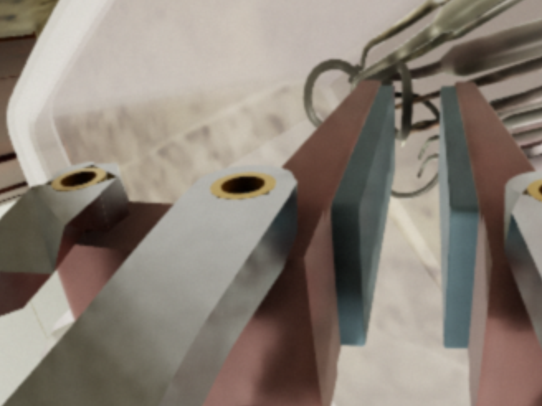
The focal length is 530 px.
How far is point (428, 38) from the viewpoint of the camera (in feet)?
0.354

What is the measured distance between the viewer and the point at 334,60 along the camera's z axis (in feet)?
0.410

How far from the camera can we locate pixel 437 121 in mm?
114

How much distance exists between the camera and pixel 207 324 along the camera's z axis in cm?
3.0

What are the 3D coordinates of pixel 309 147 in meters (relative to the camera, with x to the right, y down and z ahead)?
(0.005, -0.007, 0.070)

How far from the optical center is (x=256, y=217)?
0.041 meters

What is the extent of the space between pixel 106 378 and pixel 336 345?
38 millimetres

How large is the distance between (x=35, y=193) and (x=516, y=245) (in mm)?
45

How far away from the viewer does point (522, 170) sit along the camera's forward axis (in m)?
0.057

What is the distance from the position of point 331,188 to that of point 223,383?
0.024m

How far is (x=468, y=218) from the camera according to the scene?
0.169 feet

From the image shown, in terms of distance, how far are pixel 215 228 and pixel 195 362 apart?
1.4cm

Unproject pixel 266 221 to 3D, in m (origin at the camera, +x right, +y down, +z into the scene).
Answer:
(0.000, 0.001, 0.040)

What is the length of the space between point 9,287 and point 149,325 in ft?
0.052

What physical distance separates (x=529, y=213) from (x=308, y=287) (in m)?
0.020

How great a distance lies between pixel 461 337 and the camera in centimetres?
5.8

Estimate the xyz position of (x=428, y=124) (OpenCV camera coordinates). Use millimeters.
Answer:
(36, -18, 115)

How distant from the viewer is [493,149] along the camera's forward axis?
0.209 feet
